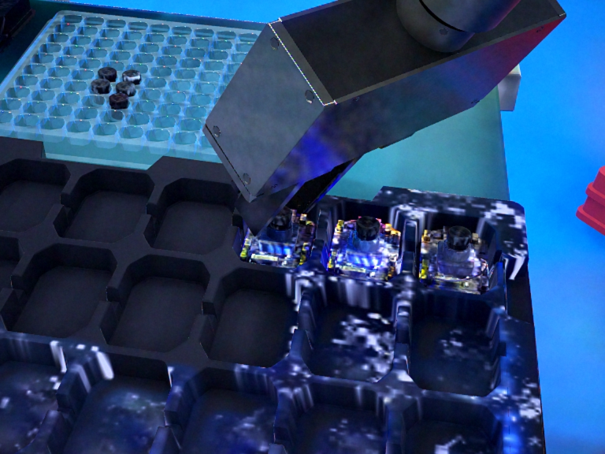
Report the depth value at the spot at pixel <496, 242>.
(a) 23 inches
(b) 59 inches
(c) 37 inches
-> a
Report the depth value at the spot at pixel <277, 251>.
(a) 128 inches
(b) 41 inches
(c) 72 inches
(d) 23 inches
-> d
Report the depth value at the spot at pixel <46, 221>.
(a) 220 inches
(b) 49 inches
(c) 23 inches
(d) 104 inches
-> c
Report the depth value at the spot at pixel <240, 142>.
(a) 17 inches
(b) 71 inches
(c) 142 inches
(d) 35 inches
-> a
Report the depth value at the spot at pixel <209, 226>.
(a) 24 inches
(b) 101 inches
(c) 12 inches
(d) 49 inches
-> a
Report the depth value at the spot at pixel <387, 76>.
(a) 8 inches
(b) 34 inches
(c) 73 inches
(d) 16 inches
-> d
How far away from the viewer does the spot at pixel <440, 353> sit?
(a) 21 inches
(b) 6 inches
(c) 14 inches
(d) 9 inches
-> a
